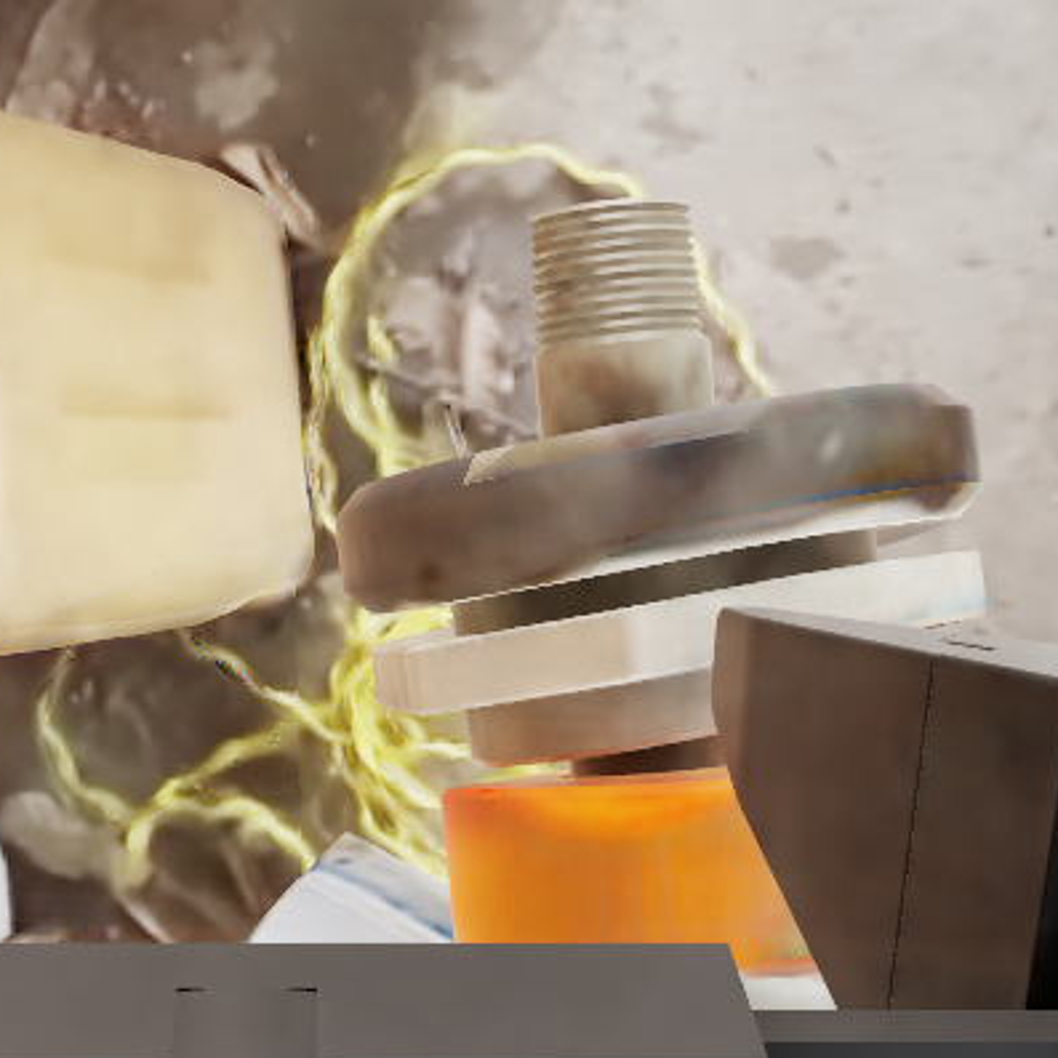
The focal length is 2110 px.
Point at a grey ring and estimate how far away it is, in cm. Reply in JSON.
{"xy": [643, 536], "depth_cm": 22.0}
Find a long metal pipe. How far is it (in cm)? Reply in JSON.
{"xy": [624, 265], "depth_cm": 23.6}
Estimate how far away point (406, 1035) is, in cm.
9.8
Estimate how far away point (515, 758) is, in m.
0.243
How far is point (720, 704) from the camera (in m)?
0.200
